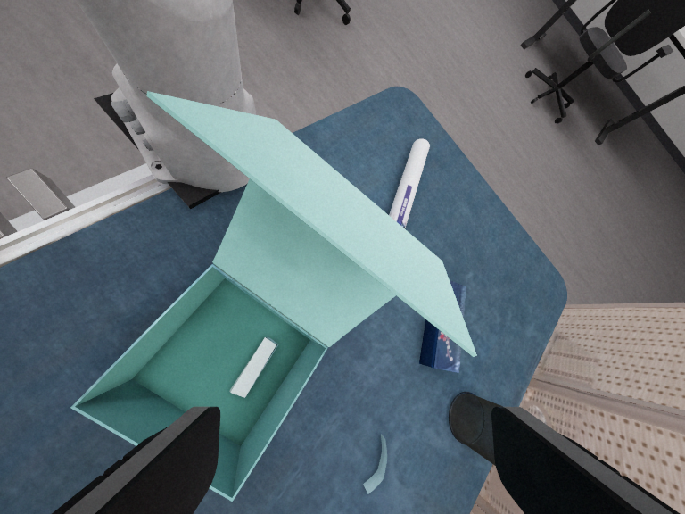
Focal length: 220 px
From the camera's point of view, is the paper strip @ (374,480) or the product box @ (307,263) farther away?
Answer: the paper strip
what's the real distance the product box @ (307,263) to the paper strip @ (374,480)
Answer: 34.8 centimeters
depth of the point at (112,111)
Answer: 31.6 centimeters
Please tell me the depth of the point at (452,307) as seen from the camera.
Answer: 11.6 centimeters
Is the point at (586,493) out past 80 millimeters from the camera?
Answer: no
